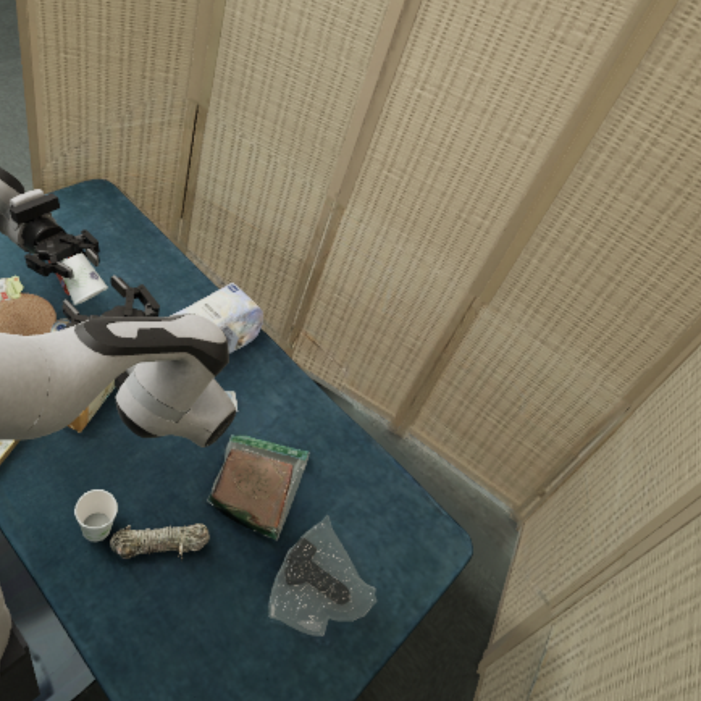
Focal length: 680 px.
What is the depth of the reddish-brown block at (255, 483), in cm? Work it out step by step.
True size ≈ 18.8 cm
Edge pixels: (241, 524), (271, 442)
Size in pixels = √((271 - 241)² + (524 - 442)²) = 87 px
Depth = focal length × true size / size in pixels = 680 × 18.8 / 87 = 146.9 cm
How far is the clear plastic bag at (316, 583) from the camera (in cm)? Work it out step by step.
True size ≈ 18.6 cm
Edge pixels: (269, 614), (351, 561)
Size in pixels = √((351 - 269)² + (614 - 561)²) = 98 px
Depth = focal length × true size / size in pixels = 680 × 18.6 / 98 = 129.1 cm
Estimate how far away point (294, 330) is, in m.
2.424
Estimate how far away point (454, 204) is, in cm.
180.4
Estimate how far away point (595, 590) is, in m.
1.487
